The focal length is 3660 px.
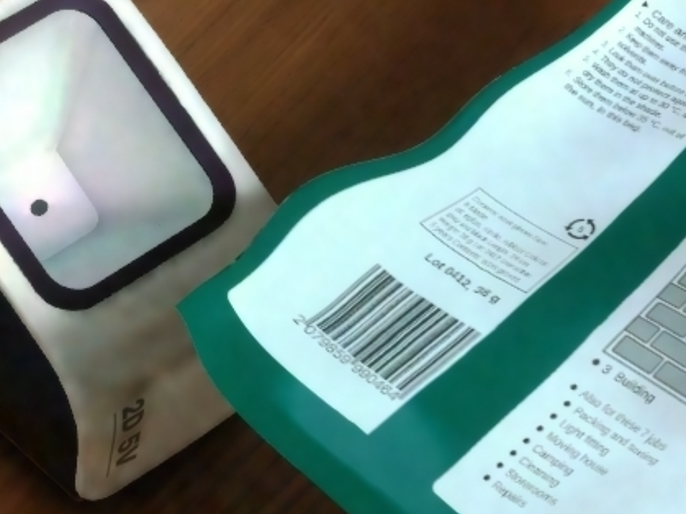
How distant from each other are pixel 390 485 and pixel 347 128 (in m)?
0.27

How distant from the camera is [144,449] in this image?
3.432 ft

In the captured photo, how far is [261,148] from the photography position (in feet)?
3.75

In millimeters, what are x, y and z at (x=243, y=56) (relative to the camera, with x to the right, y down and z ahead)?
(-32, -64, 1164)

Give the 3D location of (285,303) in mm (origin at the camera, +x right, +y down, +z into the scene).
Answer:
(-15, 12, 941)

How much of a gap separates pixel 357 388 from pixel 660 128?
0.12 m

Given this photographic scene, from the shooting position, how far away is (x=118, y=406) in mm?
1020

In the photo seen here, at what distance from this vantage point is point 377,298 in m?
0.94

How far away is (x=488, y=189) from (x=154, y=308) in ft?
0.36

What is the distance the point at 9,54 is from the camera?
104.1 cm

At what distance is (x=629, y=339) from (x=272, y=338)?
0.09 m

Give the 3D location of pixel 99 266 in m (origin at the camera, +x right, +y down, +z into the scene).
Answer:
(-0.069, 0.003, 1.036)

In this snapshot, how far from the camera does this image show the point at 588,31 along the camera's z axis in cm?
100.2

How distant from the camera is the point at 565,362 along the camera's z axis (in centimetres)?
92.8

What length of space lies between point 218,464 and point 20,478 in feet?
0.19

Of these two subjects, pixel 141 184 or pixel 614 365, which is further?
pixel 141 184

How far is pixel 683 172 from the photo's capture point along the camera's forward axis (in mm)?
964

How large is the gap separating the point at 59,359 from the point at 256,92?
0.580ft

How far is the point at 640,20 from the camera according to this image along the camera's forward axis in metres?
1.01
